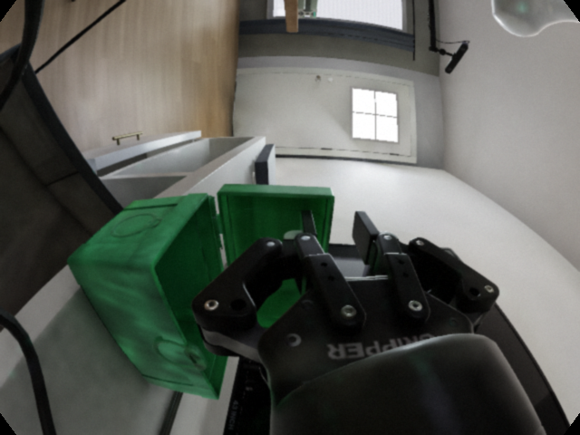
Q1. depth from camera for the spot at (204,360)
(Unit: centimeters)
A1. Roughly 11.1 cm

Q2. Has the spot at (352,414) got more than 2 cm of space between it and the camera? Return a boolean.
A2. True

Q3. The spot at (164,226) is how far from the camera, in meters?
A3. Roughly 0.107 m

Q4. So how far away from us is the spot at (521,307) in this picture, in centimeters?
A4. Roughly 59.0 cm

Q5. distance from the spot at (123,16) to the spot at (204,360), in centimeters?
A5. Roughly 119.6 cm

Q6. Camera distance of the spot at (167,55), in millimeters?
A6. Roughly 989 mm

